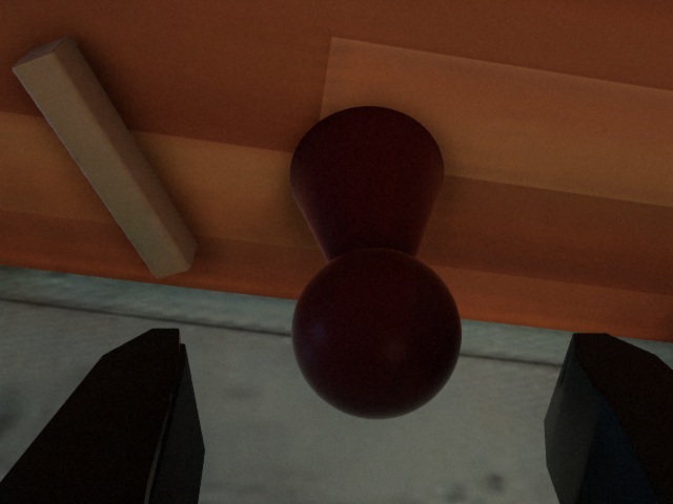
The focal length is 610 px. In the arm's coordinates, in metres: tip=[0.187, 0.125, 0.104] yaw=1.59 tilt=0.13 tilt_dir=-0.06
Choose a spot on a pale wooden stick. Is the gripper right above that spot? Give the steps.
Pale wooden stick: at (99, 155)
Where the gripper would land: (375, 367)
Gap right in the image ≈ -0.062 m
Gap up in the image ≈ 0.006 m
Image right, in the arm's axes = (cos(yaw), sin(yaw)) = (cos(1.59), sin(1.59)) = (-0.019, 1.000)
Image up, in the arm's axes = (-sin(yaw), cos(yaw)) = (-1.000, -0.019)
Move = gap right × image right + gap up × image up = -0.062 × (-0.019, 1.000) + 0.006 × (-1.000, -0.019) = (-0.005, -0.062) m
Goal = tip + move = (0.187, 0.125) + (-0.005, -0.062) = (0.182, 0.063) m
Length of the move = √((-0.005)² + (-0.062)²) = 0.062 m
Lined up (within 0.02 m)? 0.062 ≥ 0.02, so no
